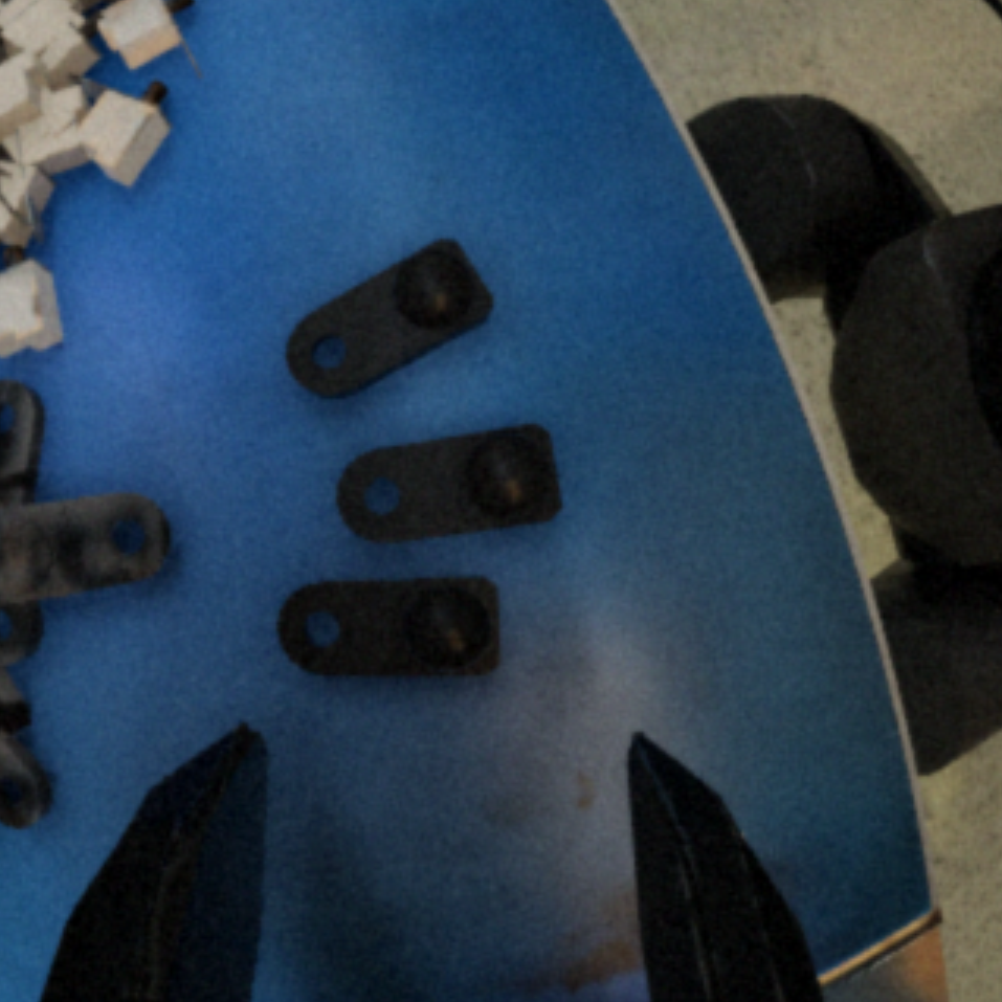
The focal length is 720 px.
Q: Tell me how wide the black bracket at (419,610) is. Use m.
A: 0.019 metres
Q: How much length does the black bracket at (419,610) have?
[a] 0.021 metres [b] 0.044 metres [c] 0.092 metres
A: b
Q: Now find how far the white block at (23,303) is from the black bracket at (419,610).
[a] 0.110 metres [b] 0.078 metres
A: a
